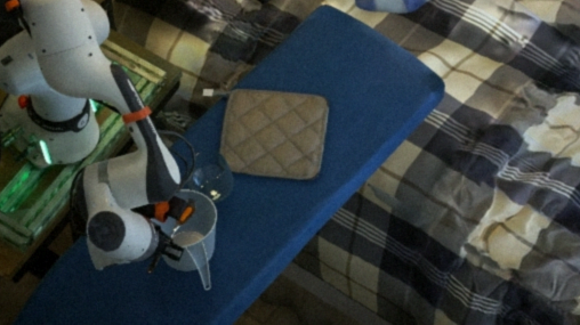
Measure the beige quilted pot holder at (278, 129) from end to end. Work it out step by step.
Physical span ≈ 21.5 cm
Edges: (221, 130), (325, 138)
Span in pixels = √((325 - 221)² + (138 - 130)²) = 104 px
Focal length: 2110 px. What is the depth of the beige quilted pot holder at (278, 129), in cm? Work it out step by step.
Distance = focal length · physical span / span in pixels = 2110 · 21.5 / 104 = 436.2 cm
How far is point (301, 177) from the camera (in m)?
4.302
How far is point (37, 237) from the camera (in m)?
4.333
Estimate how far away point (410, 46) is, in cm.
471.2
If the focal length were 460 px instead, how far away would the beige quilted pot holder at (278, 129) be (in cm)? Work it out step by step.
Distance = focal length · physical span / span in pixels = 460 · 21.5 / 104 = 95.1 cm
